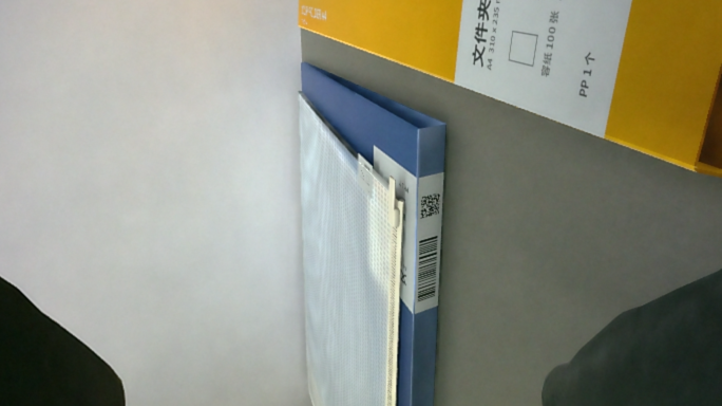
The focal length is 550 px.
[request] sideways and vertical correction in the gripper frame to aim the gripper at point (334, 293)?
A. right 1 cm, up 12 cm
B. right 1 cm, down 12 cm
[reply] B
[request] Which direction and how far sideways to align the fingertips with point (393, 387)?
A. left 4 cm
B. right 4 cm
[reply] B
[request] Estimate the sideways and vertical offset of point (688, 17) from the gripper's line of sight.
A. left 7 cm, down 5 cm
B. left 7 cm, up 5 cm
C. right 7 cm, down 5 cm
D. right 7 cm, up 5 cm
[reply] D
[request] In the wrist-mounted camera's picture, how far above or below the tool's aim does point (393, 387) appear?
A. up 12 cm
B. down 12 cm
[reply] B
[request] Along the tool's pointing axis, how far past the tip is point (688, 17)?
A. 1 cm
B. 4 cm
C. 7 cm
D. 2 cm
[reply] B
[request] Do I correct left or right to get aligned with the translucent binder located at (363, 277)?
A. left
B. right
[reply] B
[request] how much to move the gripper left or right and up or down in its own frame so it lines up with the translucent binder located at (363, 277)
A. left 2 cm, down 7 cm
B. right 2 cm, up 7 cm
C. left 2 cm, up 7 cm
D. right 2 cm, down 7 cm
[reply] D
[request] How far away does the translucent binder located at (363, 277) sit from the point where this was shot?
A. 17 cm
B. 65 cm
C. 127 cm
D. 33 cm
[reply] D
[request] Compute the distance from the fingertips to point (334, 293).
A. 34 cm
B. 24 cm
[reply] A
